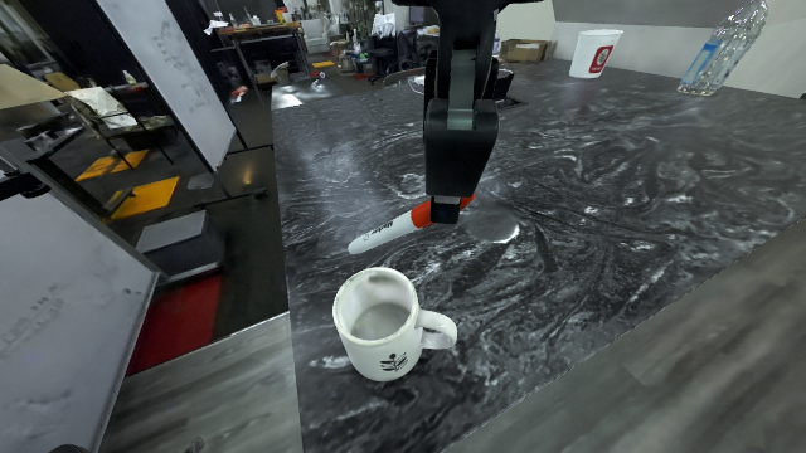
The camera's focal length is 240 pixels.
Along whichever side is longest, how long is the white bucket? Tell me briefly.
Approximately 21.4 centimetres.
